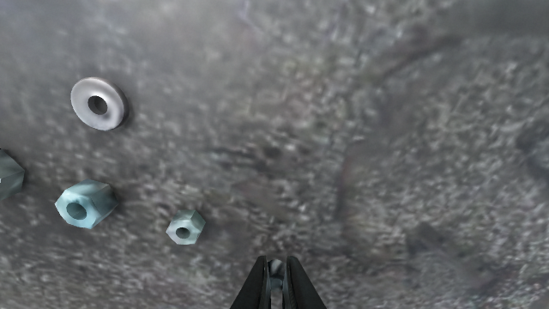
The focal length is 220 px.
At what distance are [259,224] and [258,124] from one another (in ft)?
0.15

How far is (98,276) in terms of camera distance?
11.2cm

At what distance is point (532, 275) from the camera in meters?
0.12

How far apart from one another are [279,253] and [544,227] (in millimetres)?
129

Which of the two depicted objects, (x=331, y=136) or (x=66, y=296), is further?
(x=66, y=296)

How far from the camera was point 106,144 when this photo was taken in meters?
0.09

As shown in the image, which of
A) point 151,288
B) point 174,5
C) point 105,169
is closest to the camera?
point 174,5

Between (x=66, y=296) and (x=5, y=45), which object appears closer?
(x=5, y=45)

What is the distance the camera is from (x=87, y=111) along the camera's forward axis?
0.08 meters

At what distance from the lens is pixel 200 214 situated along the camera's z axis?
98 mm

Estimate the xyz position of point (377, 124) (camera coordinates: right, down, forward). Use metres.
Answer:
(0.040, -0.012, 0.084)

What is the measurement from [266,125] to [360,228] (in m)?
0.07

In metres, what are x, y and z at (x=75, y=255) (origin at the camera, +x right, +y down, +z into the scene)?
(-0.097, 0.049, 0.107)

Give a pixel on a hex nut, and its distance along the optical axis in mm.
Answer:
(80,211), 89 mm

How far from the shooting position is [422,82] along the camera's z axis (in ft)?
0.26

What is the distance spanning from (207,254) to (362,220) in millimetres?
76

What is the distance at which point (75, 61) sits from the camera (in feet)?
0.25

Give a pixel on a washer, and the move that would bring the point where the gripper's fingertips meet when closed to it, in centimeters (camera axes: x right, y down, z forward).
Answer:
[81, 93], offset (-6.8, -6.9, -1.4)

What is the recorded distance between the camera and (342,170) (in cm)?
9.1
